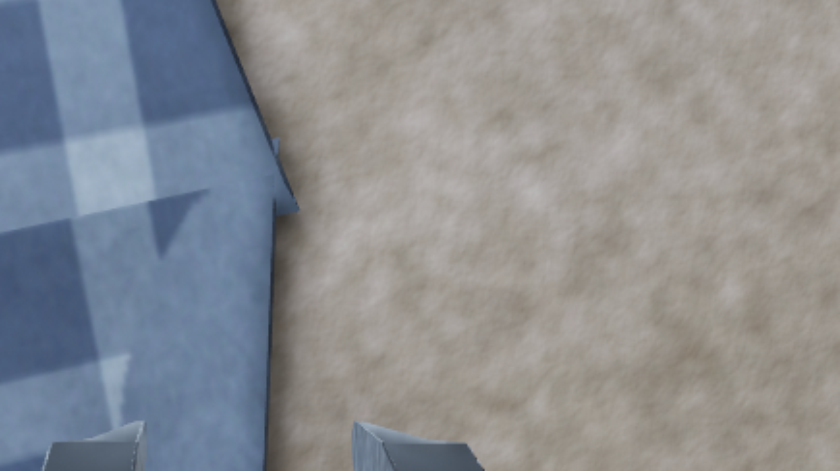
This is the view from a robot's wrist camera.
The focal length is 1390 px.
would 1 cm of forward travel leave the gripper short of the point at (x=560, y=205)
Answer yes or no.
yes
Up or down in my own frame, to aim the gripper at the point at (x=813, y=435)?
down
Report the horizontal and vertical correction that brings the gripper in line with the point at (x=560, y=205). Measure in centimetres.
right 6.0 cm, up 3.5 cm
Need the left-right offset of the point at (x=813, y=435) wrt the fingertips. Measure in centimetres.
right 11.6 cm
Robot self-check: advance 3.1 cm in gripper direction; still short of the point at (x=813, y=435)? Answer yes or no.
yes
